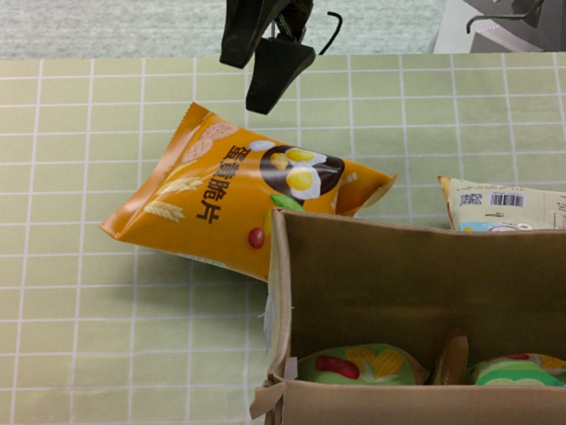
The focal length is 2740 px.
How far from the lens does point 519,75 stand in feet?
8.276

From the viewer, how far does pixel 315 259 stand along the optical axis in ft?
7.050

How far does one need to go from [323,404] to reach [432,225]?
0.418m

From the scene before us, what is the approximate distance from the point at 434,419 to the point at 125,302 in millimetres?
408

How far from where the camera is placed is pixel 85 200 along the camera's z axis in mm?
2411

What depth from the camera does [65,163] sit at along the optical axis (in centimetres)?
244.7

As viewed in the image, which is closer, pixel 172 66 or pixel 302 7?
pixel 302 7

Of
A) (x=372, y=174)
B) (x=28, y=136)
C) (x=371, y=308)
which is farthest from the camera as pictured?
(x=28, y=136)

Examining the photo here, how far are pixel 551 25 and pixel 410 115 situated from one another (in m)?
0.340

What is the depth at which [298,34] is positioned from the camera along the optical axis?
2.418 metres

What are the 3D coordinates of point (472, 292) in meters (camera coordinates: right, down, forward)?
(0.149, 0.063, 2.151)

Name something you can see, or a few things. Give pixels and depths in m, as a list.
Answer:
- orange chip bag (232,182): 2.291 m
- brown wrapped snack bar (458,345): 2.151 m

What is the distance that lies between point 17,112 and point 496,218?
1.585 ft

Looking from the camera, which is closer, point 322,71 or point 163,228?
point 163,228

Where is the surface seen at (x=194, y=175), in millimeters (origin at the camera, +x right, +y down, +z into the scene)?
(-75, -31, 2309)

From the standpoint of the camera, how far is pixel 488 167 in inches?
95.66

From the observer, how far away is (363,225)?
2114mm

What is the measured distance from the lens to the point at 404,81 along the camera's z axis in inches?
99.23
